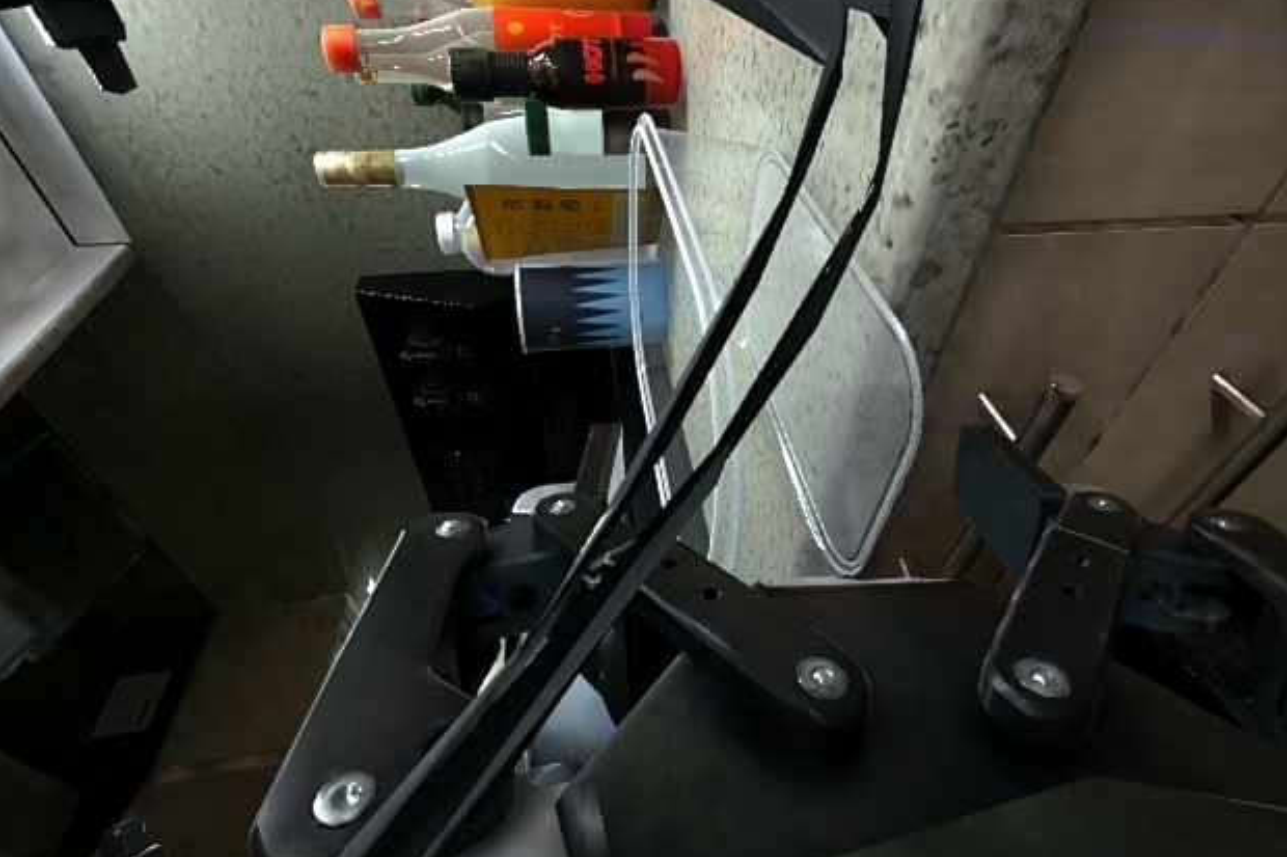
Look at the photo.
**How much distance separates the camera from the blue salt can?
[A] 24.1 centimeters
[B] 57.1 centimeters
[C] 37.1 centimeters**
[B] 57.1 centimeters

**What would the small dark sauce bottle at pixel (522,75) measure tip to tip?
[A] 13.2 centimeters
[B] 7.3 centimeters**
[A] 13.2 centimeters

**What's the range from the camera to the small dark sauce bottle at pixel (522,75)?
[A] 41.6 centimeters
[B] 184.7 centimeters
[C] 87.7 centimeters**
[A] 41.6 centimeters

